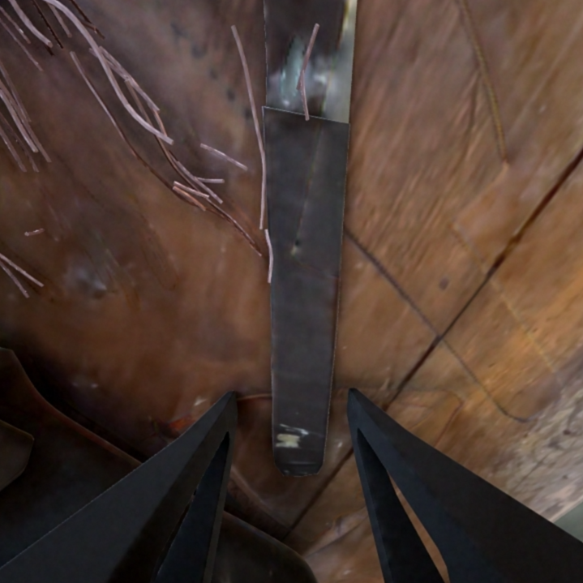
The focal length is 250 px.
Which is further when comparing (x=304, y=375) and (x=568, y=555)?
(x=304, y=375)

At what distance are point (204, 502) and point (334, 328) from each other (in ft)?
0.23

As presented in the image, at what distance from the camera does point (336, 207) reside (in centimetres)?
7.3

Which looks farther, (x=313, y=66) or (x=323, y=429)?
(x=323, y=429)

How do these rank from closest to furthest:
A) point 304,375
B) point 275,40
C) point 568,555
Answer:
1. point 568,555
2. point 275,40
3. point 304,375

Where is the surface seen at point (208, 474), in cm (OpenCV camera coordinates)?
(-2.8, 6.1, 8.1)

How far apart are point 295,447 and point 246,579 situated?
5.2 cm

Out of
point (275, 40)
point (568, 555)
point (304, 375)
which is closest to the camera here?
point (568, 555)

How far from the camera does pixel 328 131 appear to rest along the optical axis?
2.60 inches

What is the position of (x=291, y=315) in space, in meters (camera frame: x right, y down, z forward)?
(0.000, 0.009, 0.085)

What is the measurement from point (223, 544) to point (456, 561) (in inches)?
4.04

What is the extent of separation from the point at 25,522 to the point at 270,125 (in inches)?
4.97

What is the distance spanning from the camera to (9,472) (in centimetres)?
6.6

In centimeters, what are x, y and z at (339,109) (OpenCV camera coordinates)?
(1.3, -4.8, 6.6)

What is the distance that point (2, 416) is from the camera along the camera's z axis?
7.3 centimetres

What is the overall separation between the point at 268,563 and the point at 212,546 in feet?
0.20

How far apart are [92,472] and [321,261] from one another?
0.11 meters

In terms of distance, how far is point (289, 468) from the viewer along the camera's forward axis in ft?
0.37

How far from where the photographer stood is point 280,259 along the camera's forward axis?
78mm

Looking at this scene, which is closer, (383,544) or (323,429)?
(383,544)

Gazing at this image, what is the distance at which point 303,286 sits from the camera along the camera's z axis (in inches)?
3.21

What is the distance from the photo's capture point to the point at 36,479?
0.237 ft

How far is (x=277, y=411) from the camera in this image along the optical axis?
10.0 centimetres
